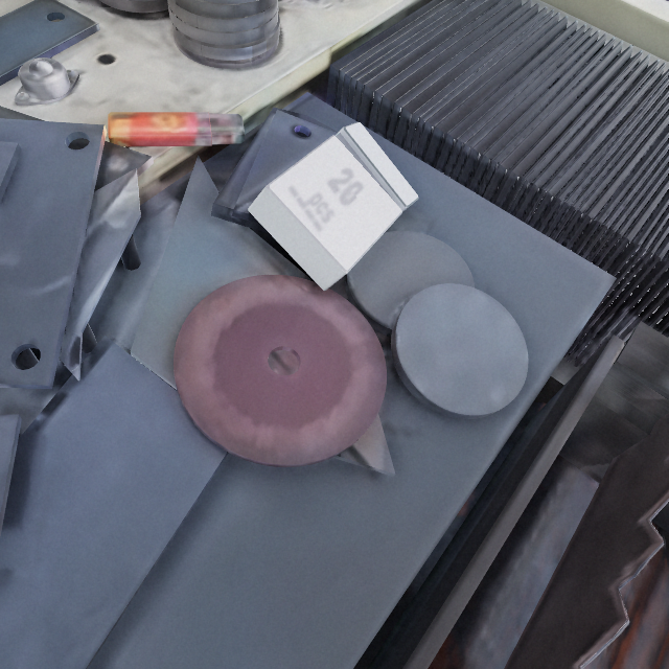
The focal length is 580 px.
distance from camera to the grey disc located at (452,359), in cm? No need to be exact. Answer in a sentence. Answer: The distance between the lens and the grey disc located at (452,359) is 30 cm.
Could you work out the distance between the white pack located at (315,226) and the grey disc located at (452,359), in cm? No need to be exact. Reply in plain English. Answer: Straight-line distance, the white pack located at (315,226) to the grey disc located at (452,359): 10 cm.
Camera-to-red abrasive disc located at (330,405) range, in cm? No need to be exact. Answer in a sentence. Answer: In camera coordinates, the red abrasive disc located at (330,405) has a depth of 28 cm.
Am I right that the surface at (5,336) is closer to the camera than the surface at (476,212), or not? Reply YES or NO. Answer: YES
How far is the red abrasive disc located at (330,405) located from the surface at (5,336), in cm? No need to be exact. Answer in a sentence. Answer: Measured in 3D, the distance from the red abrasive disc located at (330,405) to the surface at (5,336) is 15 cm.
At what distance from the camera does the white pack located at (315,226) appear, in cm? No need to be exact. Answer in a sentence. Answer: The white pack located at (315,226) is at a depth of 29 cm.
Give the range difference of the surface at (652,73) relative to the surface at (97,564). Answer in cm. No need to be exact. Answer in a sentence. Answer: The surface at (652,73) sits deeper in the scene than the surface at (97,564), by 25 cm.
